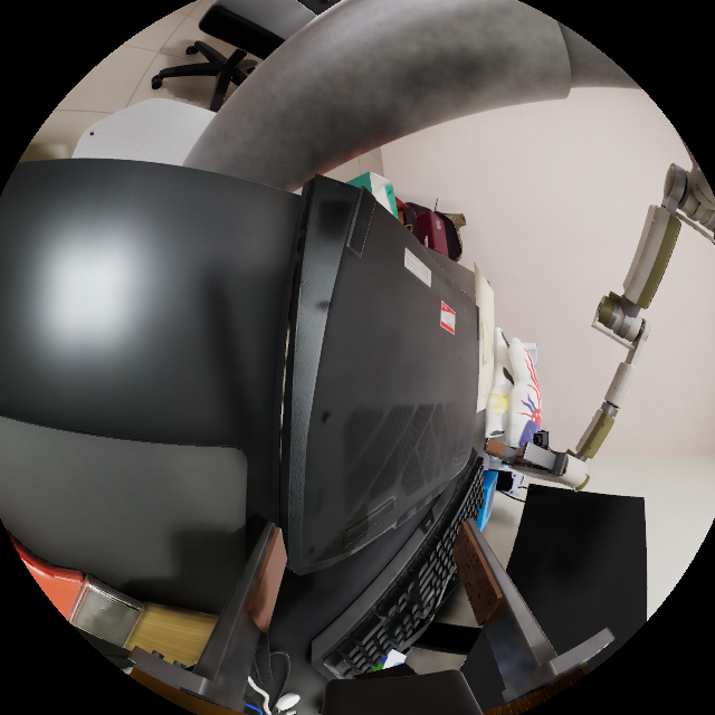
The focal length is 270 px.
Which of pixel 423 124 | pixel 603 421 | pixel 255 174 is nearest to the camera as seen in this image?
pixel 423 124

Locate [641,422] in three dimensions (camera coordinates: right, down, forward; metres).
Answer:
(1.515, 0.348, 0.830)

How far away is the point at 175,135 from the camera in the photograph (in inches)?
13.02

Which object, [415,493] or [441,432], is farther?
[441,432]

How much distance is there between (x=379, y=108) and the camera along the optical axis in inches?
5.62

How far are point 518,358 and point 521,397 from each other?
9.3cm

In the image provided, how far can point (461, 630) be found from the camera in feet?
0.985

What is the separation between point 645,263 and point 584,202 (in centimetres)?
110.6

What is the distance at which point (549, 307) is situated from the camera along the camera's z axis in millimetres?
1151

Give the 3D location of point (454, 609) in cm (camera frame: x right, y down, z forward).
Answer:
(25.1, 65.3, 45.0)

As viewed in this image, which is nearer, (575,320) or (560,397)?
(575,320)

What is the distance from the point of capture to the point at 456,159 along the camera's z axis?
4.306 feet

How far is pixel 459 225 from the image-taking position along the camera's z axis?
4.090ft

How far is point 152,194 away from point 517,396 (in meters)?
0.630

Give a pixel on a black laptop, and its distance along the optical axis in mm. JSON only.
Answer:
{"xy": [371, 346], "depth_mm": 161}

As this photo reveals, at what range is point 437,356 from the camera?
9.66 inches

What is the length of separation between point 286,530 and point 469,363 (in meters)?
0.304

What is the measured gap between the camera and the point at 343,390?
5.60 inches
